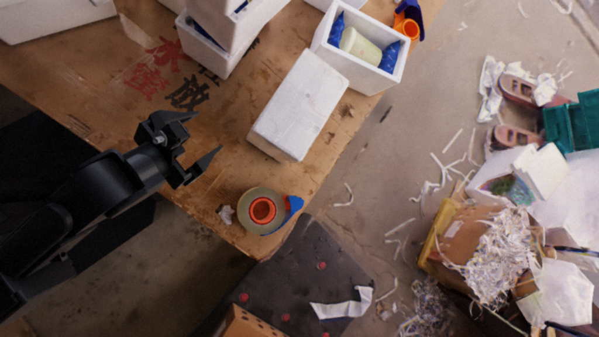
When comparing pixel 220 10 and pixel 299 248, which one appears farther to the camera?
pixel 299 248

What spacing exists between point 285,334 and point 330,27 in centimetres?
133.3

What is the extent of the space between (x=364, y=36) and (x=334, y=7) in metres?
0.145

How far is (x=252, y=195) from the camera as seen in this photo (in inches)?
30.47

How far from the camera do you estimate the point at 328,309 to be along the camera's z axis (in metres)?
1.445

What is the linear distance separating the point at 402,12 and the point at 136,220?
1305mm

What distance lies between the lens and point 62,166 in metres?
1.124

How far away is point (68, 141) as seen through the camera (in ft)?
3.723

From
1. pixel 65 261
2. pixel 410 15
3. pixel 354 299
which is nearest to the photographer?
pixel 65 261

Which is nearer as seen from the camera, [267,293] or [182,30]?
[182,30]

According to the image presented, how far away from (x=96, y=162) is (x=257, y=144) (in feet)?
1.530

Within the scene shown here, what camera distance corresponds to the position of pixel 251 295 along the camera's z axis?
1.344 meters

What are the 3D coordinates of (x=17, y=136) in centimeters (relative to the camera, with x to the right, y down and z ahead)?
(-106.2, -12.0, 108.6)

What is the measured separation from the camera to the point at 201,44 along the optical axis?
680 mm

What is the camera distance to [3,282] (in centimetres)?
39.7

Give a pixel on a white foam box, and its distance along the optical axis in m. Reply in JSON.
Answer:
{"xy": [283, 127], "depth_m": 0.694}

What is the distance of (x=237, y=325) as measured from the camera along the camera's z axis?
116.8cm

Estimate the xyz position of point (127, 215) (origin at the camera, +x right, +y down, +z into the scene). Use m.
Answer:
(-0.704, 0.191, 1.183)

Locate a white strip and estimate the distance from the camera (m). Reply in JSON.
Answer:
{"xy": [365, 295], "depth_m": 1.493}
